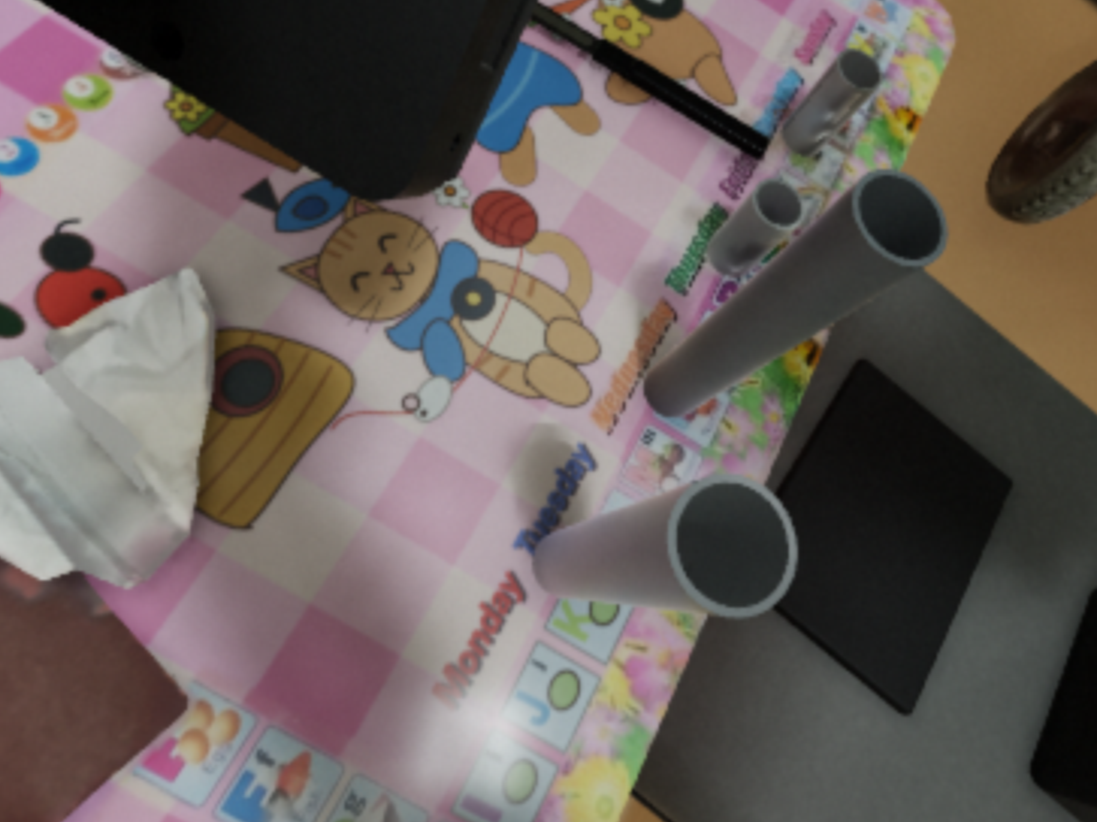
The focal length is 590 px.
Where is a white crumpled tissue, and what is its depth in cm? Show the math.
Position in the image: (19, 475)
Opposite edges: (46, 333), (138, 586)
Apparent size = sqrt((138 - 46)**2 + (586 - 333)**2) = 269 px
True size ~ 10.0 cm
Depth = focal length * true size / apparent size = 590 * 10.0 / 269 = 21.9 cm
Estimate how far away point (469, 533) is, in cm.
24.0
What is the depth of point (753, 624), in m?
0.378
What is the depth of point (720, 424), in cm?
27.9
